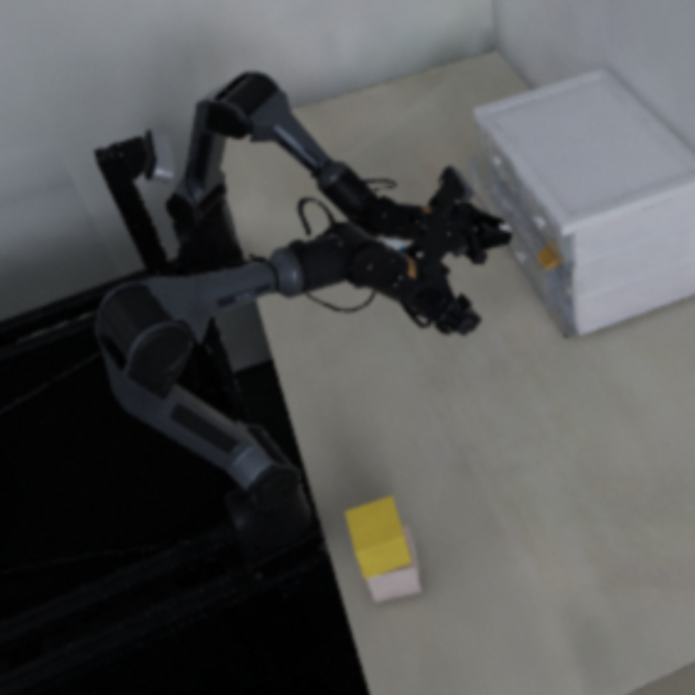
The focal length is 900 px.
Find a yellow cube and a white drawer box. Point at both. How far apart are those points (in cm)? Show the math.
Yellow cube: at (370, 532), depth ≈ 106.5 cm
White drawer box: at (635, 248), depth ≈ 133.8 cm
Offset across the image ≈ 49.6 cm
Depth offset = 133.8 - 106.5 = 27.3 cm
Distance = sqrt(offset across the image^2 + depth offset^2) = sqrt(49.6^2 + 27.3^2) = 56.6 cm
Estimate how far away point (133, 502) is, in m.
1.288
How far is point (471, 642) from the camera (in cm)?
107.2
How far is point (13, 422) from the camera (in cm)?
143.4
